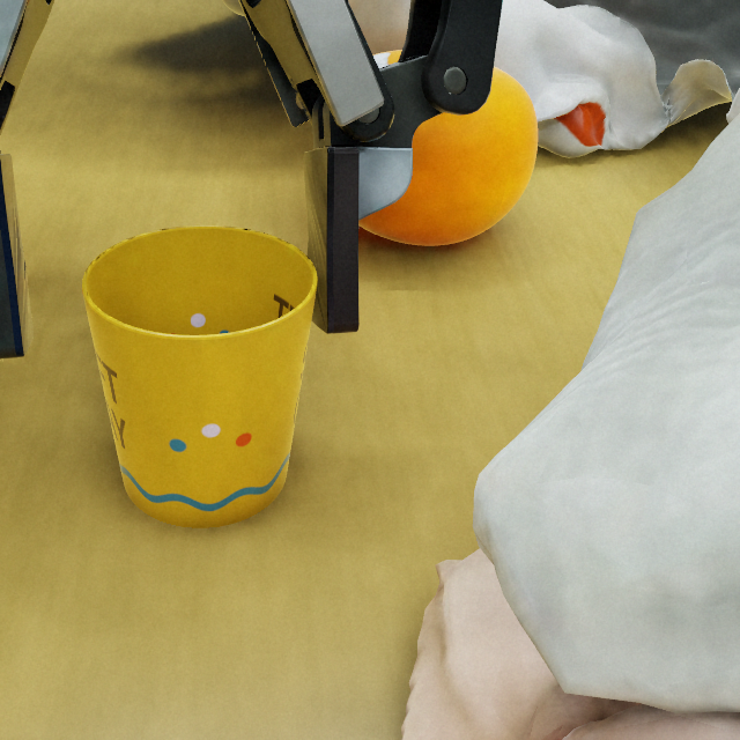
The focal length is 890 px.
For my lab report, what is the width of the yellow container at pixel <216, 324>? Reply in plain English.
roughly 4.1 cm
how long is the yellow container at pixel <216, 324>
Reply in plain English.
Around 6.5 cm long.
